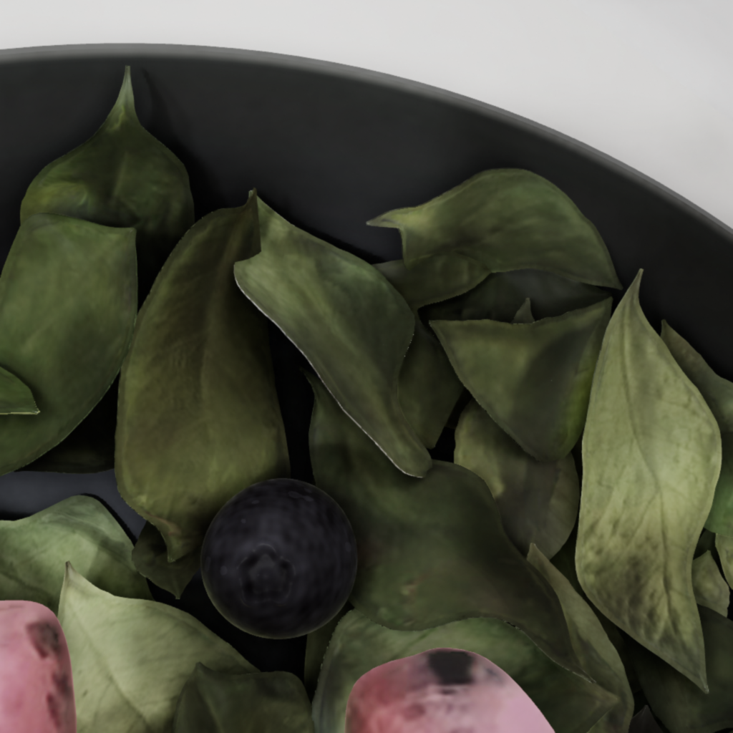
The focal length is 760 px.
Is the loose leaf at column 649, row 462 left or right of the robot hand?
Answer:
Right.
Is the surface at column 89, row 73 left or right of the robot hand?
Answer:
Left.
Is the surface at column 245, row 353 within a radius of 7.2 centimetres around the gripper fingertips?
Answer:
Yes.
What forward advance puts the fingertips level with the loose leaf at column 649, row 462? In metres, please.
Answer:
0.033 metres.
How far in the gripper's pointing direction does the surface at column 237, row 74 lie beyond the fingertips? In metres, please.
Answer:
0.038 metres.
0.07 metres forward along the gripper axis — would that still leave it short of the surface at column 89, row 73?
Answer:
No.
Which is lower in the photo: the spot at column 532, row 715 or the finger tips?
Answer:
The spot at column 532, row 715.
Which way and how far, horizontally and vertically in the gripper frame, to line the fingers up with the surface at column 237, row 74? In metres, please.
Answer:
Left by 0.001 metres and up by 0.041 metres.
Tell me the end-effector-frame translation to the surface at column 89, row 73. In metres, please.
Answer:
Left by 0.017 metres, up by 0.041 metres and forward by 0.034 metres.
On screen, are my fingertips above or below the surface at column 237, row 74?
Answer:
Below.
